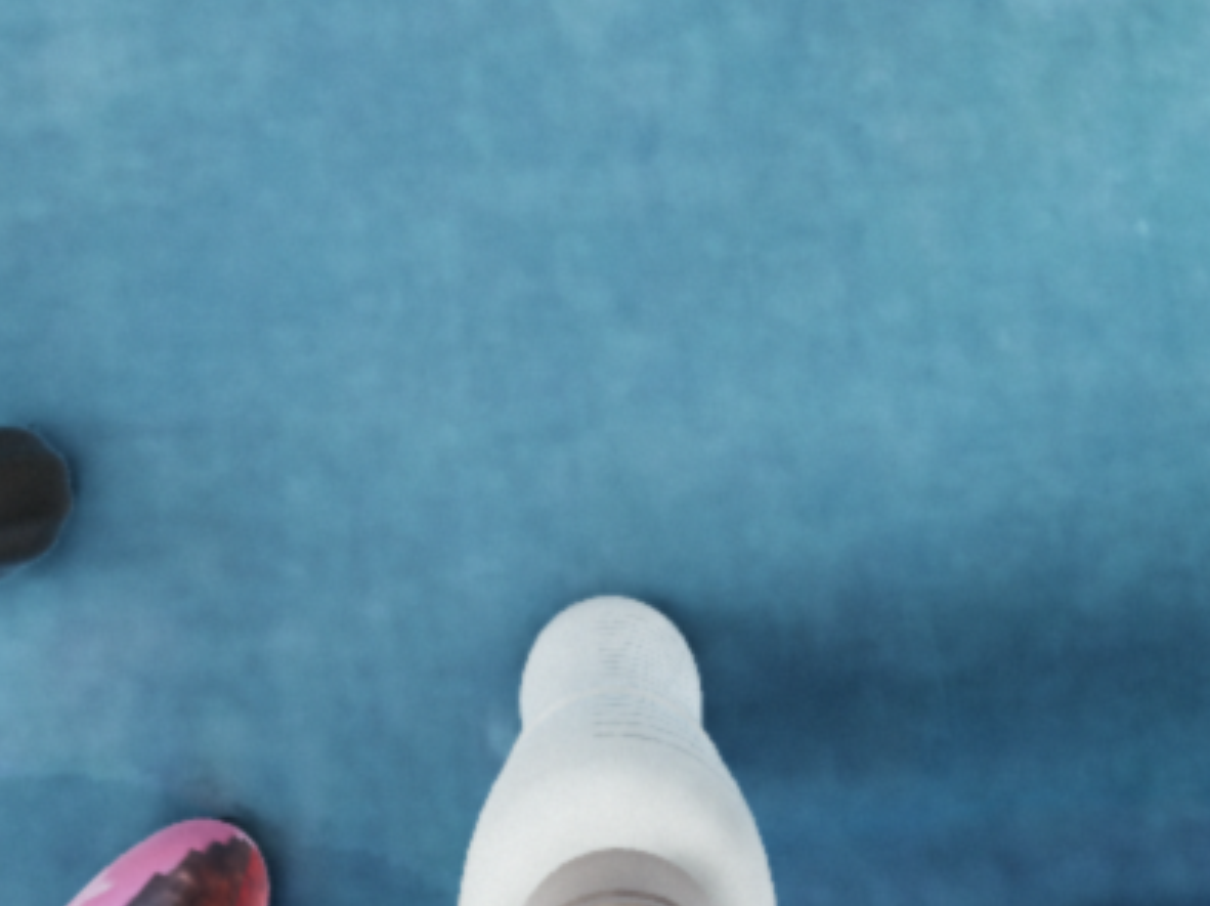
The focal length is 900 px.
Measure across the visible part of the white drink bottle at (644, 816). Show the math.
Real span: about 5.7 cm
Edge pixels: (476, 825), (749, 811)
Span in pixels = sqrt((749 - 476)^2 + (825 - 811)^2) = 273 px
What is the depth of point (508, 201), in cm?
37.3
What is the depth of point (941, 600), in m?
0.356
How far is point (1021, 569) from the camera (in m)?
0.358
